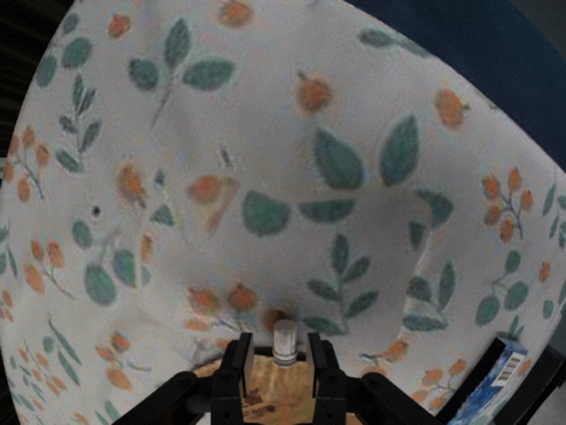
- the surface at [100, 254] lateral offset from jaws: Left: 13.5 cm
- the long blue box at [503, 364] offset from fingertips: Right: 20.6 cm; down: 5.9 cm; forward: 0.9 cm
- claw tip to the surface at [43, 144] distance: 24.3 cm
